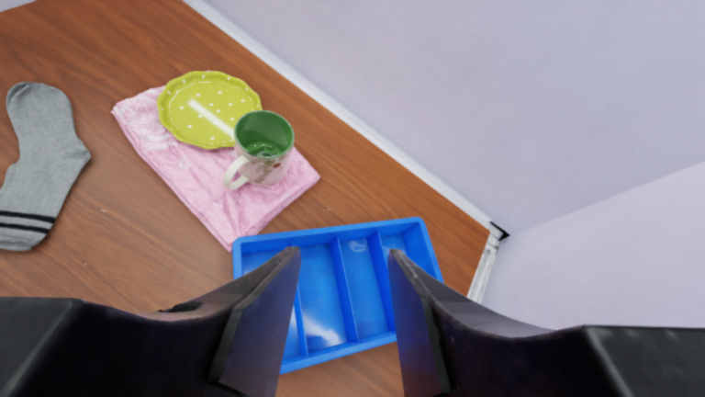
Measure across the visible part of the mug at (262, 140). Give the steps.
Real size ≈ 14.0 cm
Endpoints: (253, 183), (269, 111)
Size in pixels = √((269 - 253)² + (183 - 111)²) = 74 px
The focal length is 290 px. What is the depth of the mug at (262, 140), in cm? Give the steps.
Distance from the camera = focal length × real size / size in pixels = 290 × 14.0 / 74 = 54.9 cm
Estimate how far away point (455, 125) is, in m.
0.622
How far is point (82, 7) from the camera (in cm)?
63.0
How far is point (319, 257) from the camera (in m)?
0.559
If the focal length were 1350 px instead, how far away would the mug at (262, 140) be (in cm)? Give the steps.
Distance from the camera = focal length × real size / size in pixels = 1350 × 14.0 / 74 = 255.4 cm
